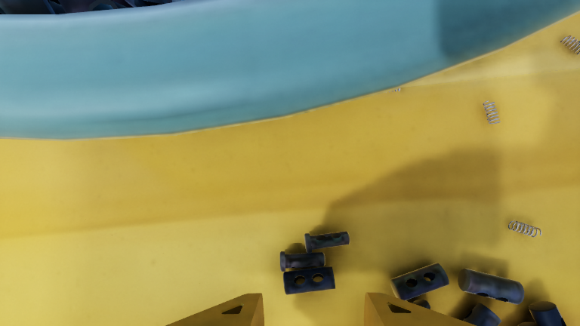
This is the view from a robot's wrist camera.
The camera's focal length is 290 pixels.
What is the depth value of the spot at (554,250)?
=> The spot at (554,250) sits about 10.8 centimeters away.
Check which of the spot at (296,35) and the spot at (158,204) is farther from the camera.
=> Probably the spot at (158,204).
I'd like the distance from the camera to the dark plug @ (306,258).
=> The camera is 10.7 centimeters from the dark plug @ (306,258).
How much distance separates the camera from the spot at (285,207)?
=> Maybe 11.6 centimeters.
What's the z-distance of the spot at (303,293) from the camera?
=> Its depth is about 11.0 centimeters.
